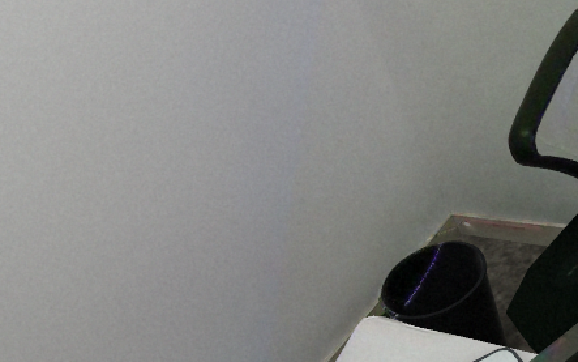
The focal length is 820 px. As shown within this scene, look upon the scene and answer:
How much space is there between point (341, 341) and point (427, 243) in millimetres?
333

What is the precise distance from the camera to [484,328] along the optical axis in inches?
58.05

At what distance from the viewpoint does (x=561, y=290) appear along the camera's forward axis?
1.033 metres

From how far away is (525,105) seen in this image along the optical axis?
41.09 inches

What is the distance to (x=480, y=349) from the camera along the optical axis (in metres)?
0.645

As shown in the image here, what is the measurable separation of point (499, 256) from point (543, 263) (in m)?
0.797

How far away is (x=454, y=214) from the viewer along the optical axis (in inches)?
78.49

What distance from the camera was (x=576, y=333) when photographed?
25.2cm

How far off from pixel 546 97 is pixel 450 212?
99.7 centimetres

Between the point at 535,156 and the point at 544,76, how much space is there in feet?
0.352

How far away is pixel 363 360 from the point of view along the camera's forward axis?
2.294ft

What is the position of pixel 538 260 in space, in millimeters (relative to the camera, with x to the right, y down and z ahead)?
(343, 110, 1114)

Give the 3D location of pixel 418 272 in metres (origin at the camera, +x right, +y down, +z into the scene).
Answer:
(0.257, 0.181, 1.623)

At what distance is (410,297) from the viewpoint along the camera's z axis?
1626 mm

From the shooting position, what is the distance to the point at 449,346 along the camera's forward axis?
26.12 inches

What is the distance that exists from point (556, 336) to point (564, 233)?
203 millimetres

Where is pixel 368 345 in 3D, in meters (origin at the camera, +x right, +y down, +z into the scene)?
(0.069, 0.142, 0.711)
